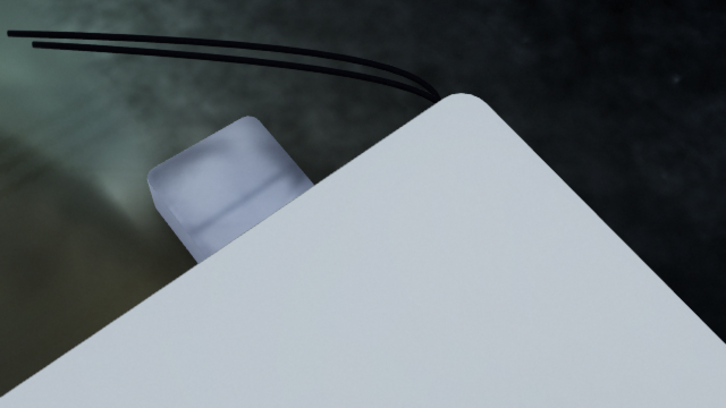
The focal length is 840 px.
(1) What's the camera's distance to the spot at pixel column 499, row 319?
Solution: 33 cm
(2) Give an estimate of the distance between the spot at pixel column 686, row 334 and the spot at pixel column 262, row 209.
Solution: 49 cm
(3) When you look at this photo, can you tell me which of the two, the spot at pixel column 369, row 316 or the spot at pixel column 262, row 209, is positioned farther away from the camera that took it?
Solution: the spot at pixel column 262, row 209
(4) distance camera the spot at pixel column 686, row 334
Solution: 34 cm
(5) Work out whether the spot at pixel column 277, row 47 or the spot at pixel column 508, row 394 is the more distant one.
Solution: the spot at pixel column 277, row 47
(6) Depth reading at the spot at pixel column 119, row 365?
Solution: 31 cm
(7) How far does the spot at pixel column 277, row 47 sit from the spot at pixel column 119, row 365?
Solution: 50 cm
